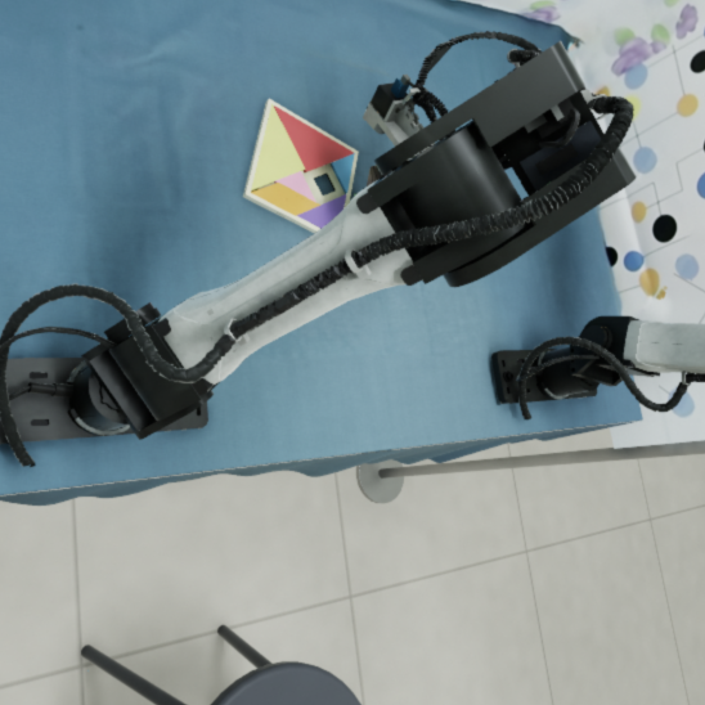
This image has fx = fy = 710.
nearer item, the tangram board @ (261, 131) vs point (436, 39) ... The tangram board @ (261, 131).
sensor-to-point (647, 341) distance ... 856 mm.
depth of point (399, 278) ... 434 mm.
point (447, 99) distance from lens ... 1012 mm.
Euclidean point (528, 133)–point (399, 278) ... 119 mm.
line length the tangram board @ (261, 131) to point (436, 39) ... 385 mm.
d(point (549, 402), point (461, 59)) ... 518 mm.
